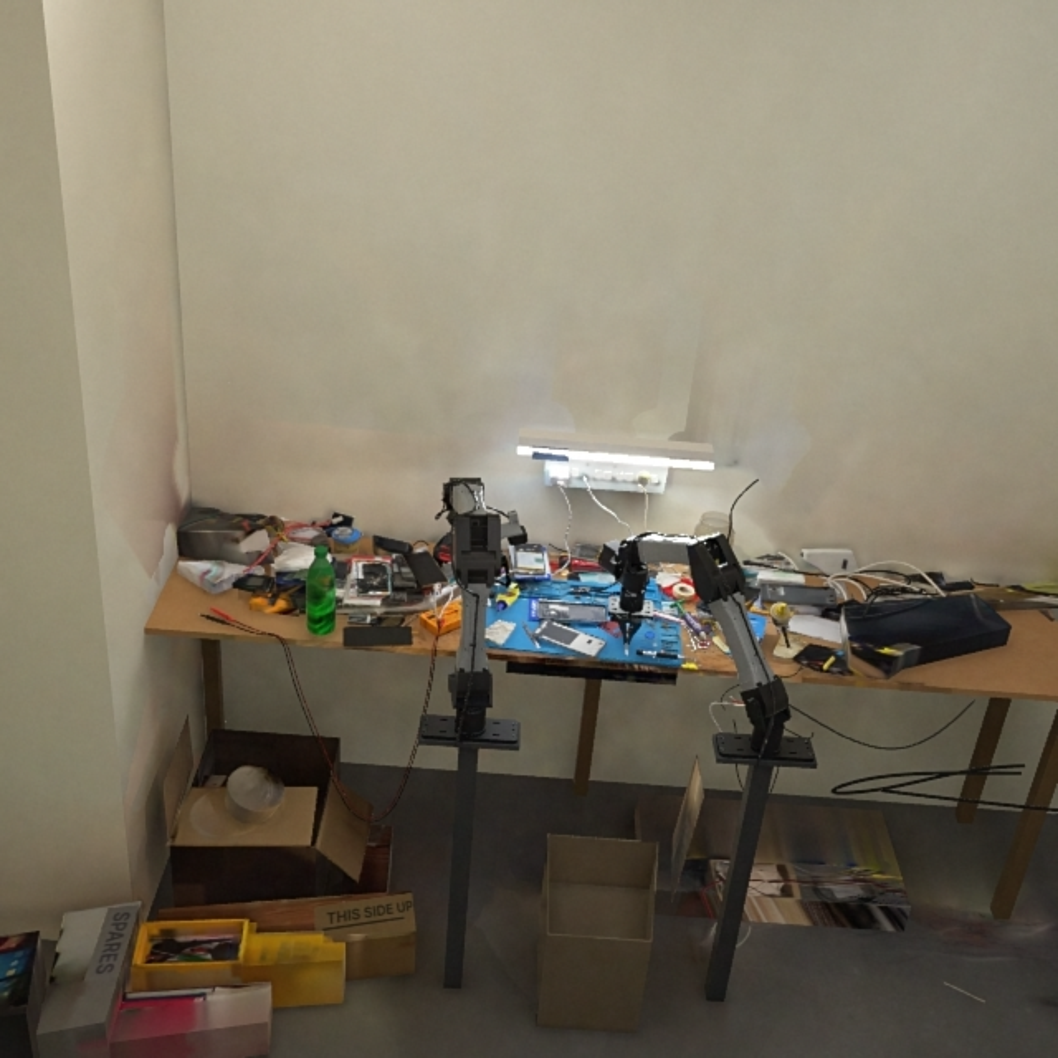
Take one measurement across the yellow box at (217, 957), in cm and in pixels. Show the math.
Physical span ≈ 46.9 cm
Edges: (135, 948), (345, 973)
Span in the image = √((345 - 135)² + (973 - 948)²) = 211 px
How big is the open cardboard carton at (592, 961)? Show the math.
Physical span ≈ 42.9 cm
Edges: (588, 1029), (601, 838)
Span in the image = √((601 - 588)² + (1029 - 838)²) = 191 px
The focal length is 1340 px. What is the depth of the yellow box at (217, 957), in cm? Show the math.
Depth = focal length · physical span / span in the image = 1340 · 46.9 / 211 = 297.8 cm
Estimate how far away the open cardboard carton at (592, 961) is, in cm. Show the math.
Depth = focal length · physical span / span in the image = 1340 · 42.9 / 191 = 301.0 cm
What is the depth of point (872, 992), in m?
3.211
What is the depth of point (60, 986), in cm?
282.4
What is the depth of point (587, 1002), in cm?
300.6
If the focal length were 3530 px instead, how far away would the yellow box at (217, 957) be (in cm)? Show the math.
Depth = focal length · physical span / span in the image = 3530 · 46.9 / 211 = 784.6 cm
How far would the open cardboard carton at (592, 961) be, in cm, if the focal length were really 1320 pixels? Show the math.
Depth = focal length · physical span / span in the image = 1320 · 42.9 / 191 = 296.5 cm
